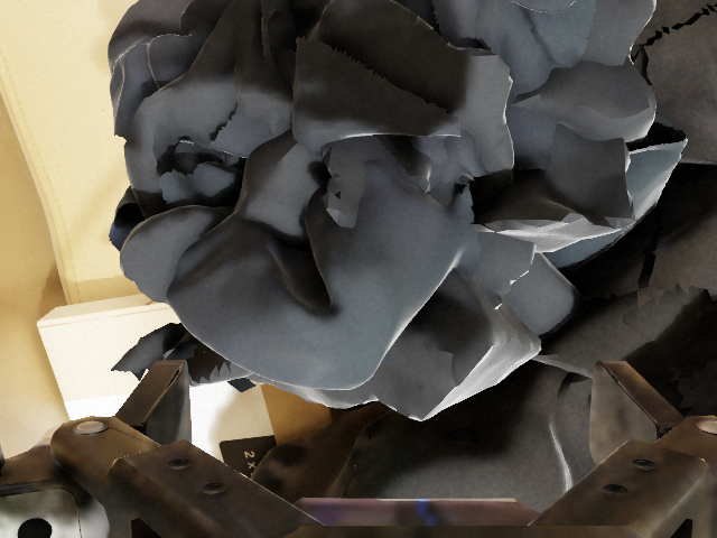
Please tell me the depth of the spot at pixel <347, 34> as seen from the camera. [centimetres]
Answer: 25
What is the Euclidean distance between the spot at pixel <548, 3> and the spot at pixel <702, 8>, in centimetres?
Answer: 13
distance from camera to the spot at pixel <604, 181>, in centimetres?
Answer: 30
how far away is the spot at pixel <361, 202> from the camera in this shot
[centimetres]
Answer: 27
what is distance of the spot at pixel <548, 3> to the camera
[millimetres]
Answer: 258
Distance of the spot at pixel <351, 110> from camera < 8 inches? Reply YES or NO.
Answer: NO.
